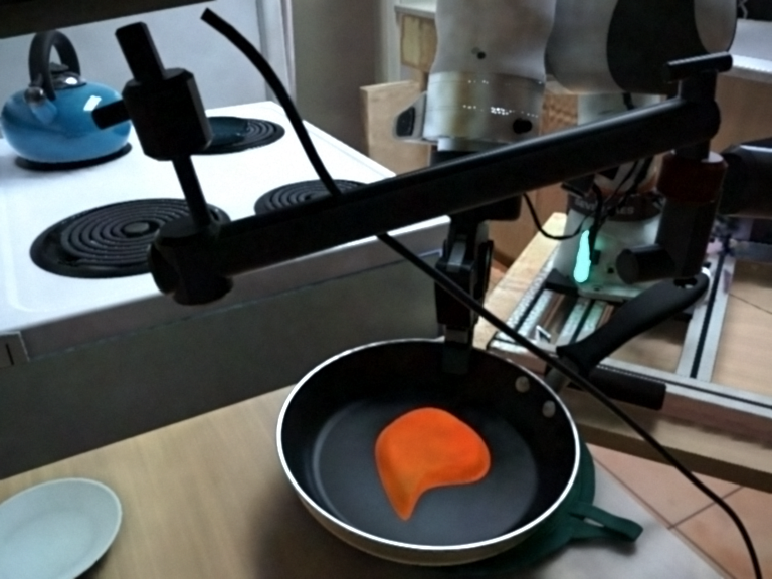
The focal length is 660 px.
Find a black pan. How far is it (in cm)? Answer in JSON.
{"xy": [357, 396], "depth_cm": 52.7}
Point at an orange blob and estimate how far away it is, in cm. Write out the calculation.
Position in the image: (451, 447)
Edge pixels: (381, 480), (472, 430)
Apparent size = √((472 − 381)² + (480 − 430)²) = 104 px
Real size ≈ 7.8 cm
Distance from the camera = focal length × real size ÷ apparent size = 660 × 7.8 ÷ 104 = 49.5 cm
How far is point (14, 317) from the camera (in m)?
0.672
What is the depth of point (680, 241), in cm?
33.8
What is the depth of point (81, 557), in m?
0.417
